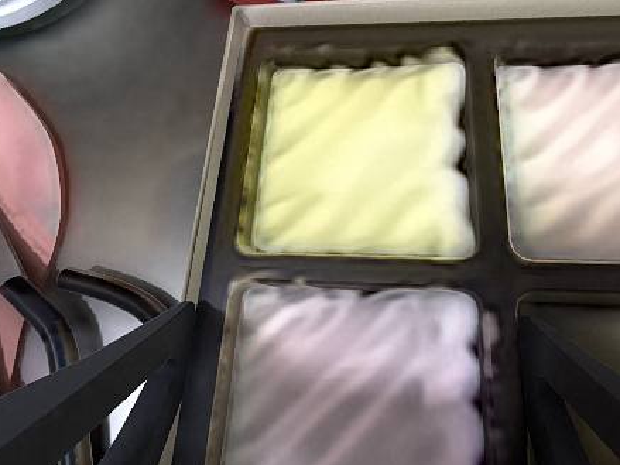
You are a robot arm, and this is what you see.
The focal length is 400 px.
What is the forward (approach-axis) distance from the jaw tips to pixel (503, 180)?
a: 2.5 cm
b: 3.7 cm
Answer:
a
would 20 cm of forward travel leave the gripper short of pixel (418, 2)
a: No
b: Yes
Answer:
a
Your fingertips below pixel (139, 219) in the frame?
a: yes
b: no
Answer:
a
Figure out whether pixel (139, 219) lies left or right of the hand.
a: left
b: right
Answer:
a
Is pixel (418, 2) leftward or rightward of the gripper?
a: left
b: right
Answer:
b
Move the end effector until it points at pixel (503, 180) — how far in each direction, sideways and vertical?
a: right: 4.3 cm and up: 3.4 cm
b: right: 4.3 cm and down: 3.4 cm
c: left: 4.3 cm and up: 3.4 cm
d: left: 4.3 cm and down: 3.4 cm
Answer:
a
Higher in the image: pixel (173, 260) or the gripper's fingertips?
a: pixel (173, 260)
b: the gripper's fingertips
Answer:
a
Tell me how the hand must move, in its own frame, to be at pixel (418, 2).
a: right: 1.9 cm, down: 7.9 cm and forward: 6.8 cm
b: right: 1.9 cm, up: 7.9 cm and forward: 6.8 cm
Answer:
b
